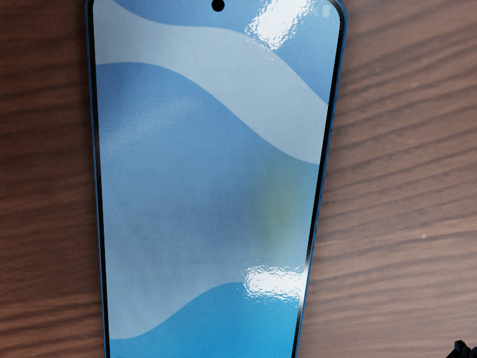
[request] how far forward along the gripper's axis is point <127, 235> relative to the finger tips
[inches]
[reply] 3.3 inches.
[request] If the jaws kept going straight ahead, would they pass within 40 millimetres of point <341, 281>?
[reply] No.
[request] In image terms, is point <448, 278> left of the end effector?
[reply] No.
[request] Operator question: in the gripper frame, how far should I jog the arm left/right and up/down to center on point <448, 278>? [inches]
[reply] Right 3.4 inches and down 1.9 inches.
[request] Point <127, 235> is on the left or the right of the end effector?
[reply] Left.
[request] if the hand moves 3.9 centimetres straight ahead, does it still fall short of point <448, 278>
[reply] Yes.
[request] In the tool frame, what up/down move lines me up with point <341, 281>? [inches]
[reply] Down 1.9 inches.
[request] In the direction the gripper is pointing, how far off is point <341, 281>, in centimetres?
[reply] 9.4 centimetres.
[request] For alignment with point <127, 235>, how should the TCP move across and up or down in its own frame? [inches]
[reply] Left 1.3 inches and down 0.9 inches.
